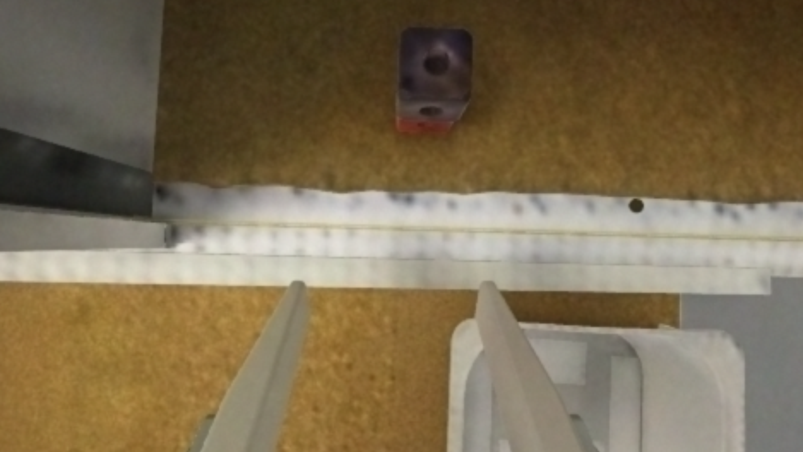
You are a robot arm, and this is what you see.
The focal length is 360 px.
**Would the purple block near [437, 64] go between two walls 20 millimeters apart?**
Nope.

**please estimate depth for the purple block near [437, 64]
In millimetres, please. Reply in plain English.**
From the lens, the purple block near [437, 64] is about 173 millimeters away.

